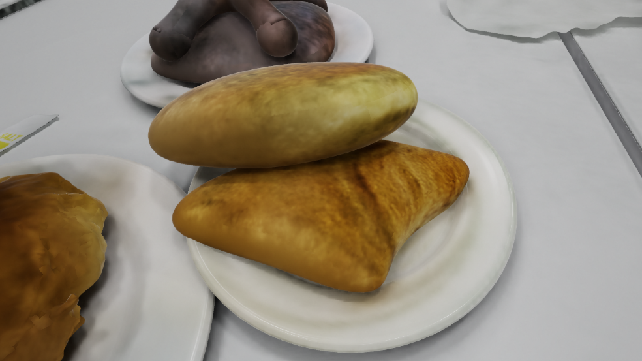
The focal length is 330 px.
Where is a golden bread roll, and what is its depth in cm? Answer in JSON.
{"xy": [292, 122], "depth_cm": 11.1}
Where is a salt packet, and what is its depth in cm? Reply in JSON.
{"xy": [40, 120], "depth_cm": 20.9}
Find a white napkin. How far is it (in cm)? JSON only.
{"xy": [472, 1], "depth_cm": 29.6}
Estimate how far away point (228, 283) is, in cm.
11.4
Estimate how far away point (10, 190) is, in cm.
12.3
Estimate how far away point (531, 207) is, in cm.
14.8
